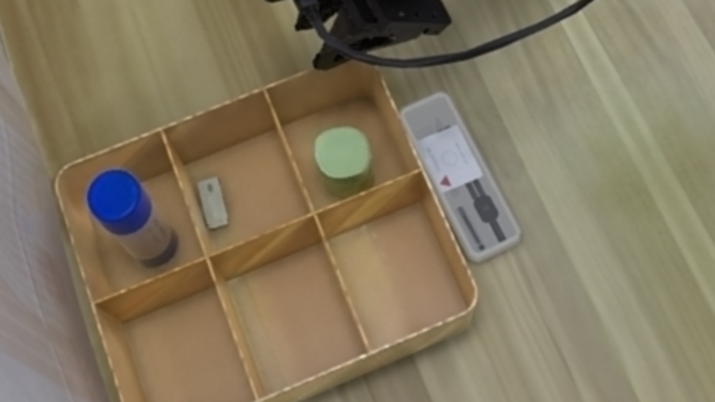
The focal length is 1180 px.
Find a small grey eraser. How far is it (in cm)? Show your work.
Position in the image: (216, 203)
Edge pixels: (207, 178), (219, 229)
Apparent span = sqrt((219 - 207)^2 + (229 - 178)^2) = 52 px
Real span: about 4.2 cm
Depth = focal length * real span / apparent span = 1180 * 4.2 / 52 = 95.3 cm
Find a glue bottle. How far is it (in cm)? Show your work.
Position in the image: (148, 249)
Edge pixels: (131, 255), (169, 224)
Apparent span = sqrt((169 - 131)^2 + (255 - 224)^2) = 49 px
Real span: about 3.5 cm
Depth = focal length * real span / apparent span = 1180 * 3.5 / 49 = 84.3 cm
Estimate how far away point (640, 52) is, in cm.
97.1
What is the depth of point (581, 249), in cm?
90.5
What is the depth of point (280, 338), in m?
0.885
